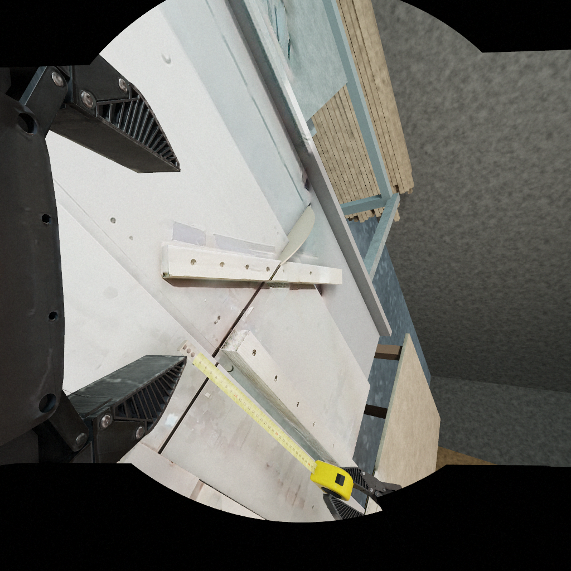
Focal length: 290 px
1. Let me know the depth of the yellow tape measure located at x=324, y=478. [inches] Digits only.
17.8
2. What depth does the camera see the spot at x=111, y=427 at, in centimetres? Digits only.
11.2
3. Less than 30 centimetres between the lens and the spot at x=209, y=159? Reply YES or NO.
NO
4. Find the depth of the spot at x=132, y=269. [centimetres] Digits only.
34.0
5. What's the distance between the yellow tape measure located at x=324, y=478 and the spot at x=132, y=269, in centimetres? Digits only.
41.6
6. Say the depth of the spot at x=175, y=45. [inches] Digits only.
15.8
